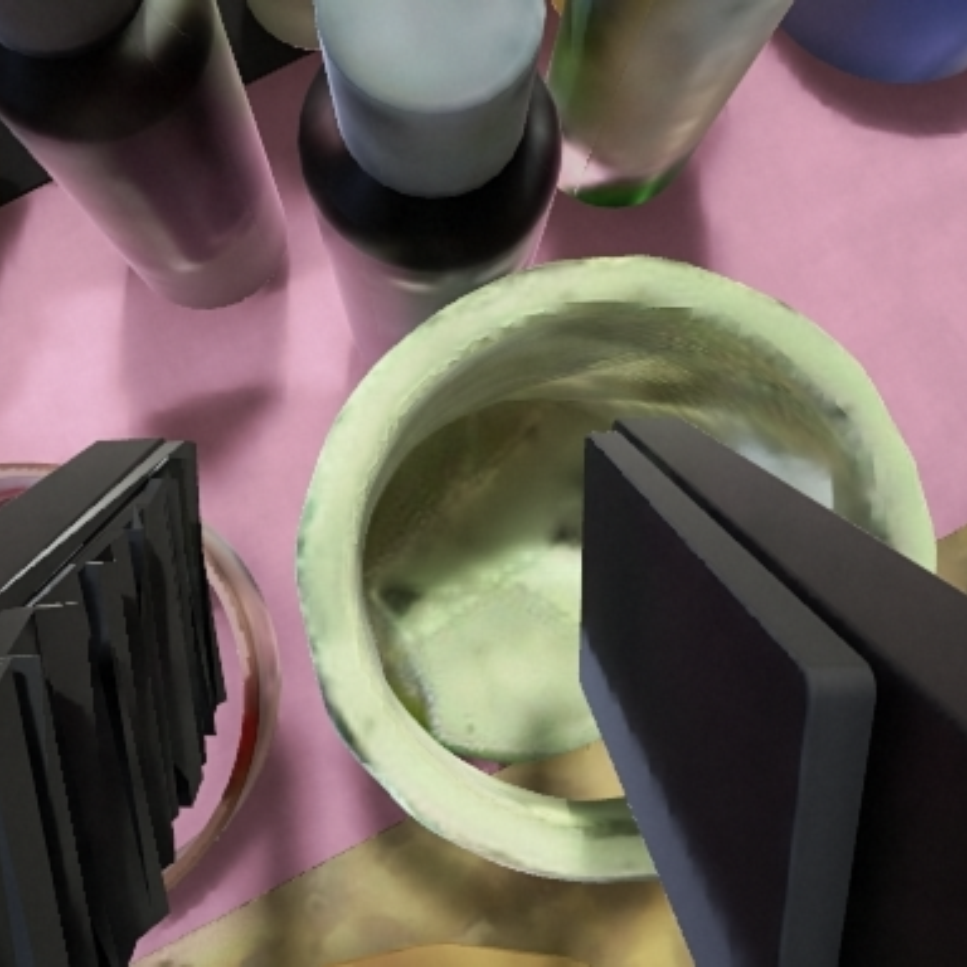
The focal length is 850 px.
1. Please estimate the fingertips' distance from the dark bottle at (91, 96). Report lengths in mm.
67
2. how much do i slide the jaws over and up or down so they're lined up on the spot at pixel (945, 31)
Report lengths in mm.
105 right / 67 up
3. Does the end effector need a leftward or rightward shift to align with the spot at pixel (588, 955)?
right
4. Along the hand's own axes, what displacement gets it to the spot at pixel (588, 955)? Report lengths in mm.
36 right / 100 down / 48 forward
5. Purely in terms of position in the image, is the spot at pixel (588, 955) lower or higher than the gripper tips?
lower
